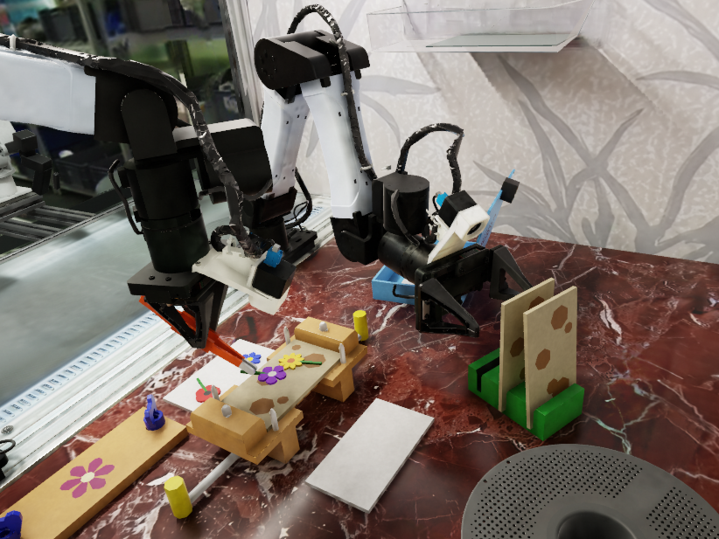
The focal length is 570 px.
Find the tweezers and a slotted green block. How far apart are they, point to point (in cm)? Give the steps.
Tweezers: at (243, 362), depth ≈ 62.1 cm
Slotted green block: at (546, 426), depth ≈ 59.7 cm
Difference across the image ≈ 32.6 cm
Depth difference = 62.1 - 59.7 = 2.4 cm
Distance = sqrt(difference across the image^2 + depth difference^2) = sqrt(32.6^2 + 2.4^2) = 32.7 cm
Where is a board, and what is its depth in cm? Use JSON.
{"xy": [118, 462], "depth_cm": 61.3}
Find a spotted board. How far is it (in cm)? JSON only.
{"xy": [550, 347], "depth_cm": 59.0}
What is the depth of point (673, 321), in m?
0.77
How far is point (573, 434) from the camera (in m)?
0.61
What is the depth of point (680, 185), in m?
0.94
